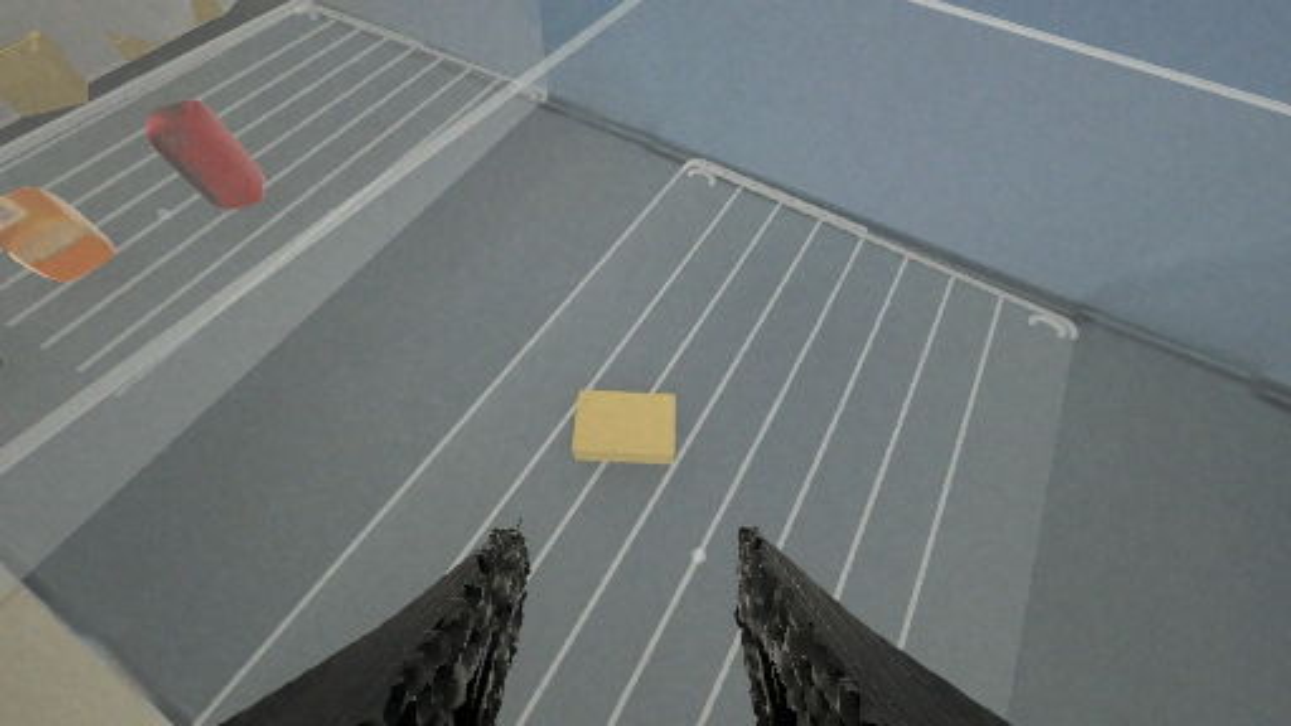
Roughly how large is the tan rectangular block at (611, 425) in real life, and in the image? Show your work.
Real span ≈ 3.2 cm
Edge pixels: (575, 424), (675, 429)
Span in the image = √((675 − 575)² + (429 − 424)²) = 100 px
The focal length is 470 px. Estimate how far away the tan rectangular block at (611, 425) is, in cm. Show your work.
Depth = focal length × real span ÷ span in the image = 470 × 3.2 ÷ 100 = 15.0 cm
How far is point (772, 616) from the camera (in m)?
0.072
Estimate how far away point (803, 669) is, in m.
0.060
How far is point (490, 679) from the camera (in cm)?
7.7
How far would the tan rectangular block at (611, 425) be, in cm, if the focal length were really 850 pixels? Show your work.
Depth = focal length × real span ÷ span in the image = 850 × 3.2 ÷ 100 = 27.2 cm
